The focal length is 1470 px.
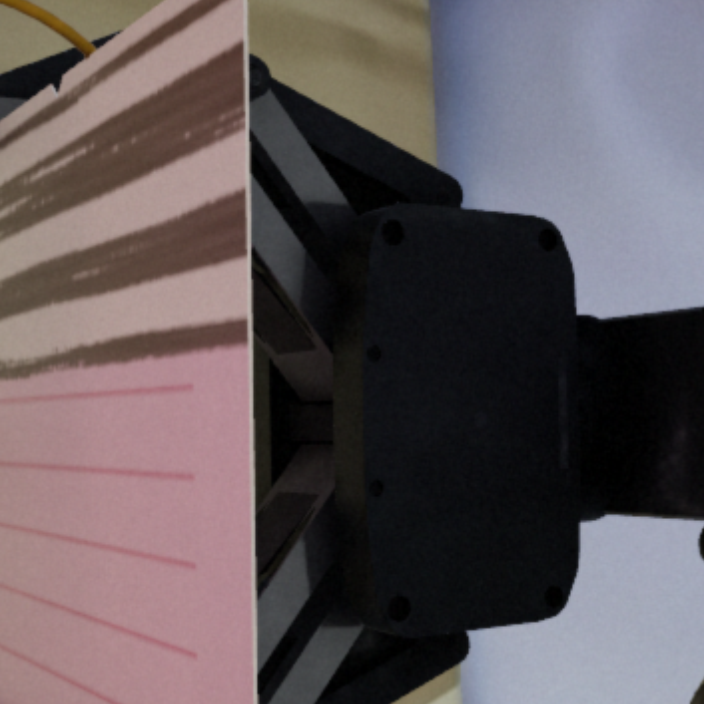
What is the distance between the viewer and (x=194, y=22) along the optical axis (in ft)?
0.547

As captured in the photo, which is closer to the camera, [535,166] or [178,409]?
[178,409]

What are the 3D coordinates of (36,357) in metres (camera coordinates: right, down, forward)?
(-0.047, 0.001, 0.224)

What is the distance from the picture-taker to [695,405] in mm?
279

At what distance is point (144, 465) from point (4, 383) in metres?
0.068

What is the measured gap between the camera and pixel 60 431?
21.3 cm

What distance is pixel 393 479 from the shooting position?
26.6 cm

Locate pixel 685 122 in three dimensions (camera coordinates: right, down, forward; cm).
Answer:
(13.0, -8.9, 57.2)

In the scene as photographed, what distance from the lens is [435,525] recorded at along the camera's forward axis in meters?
0.269

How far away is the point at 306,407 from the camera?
294mm

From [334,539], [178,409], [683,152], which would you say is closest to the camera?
[178,409]

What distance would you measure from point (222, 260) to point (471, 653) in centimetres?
48.3

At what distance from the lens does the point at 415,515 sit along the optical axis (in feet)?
0.877

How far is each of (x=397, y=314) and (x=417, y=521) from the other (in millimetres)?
38

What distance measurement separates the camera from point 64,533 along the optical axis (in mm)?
211

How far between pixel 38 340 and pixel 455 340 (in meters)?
0.083

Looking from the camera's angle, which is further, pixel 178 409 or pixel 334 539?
pixel 334 539

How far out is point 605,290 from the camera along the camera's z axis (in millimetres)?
584

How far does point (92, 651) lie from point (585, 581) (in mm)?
418

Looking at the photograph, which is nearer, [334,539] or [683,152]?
[334,539]

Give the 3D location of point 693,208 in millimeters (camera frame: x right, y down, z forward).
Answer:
(132, -56, 570)

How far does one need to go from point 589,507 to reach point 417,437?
5.3cm

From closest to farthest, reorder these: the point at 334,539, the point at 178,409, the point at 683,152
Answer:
the point at 178,409 < the point at 334,539 < the point at 683,152
